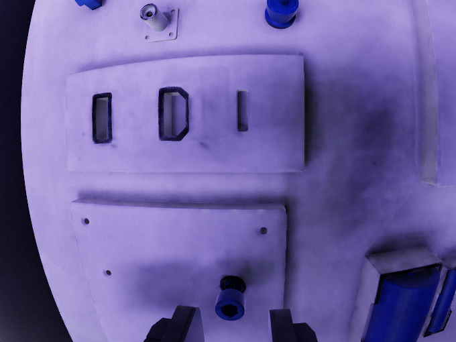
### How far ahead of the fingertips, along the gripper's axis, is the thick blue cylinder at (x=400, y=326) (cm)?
About 1.9 cm

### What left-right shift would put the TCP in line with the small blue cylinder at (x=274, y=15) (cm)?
Right: 1.5 cm

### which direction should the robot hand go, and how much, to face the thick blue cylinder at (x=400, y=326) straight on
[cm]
Right: 7.6 cm / down: 2.3 cm

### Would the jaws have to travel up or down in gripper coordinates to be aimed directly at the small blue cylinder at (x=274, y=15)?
Up

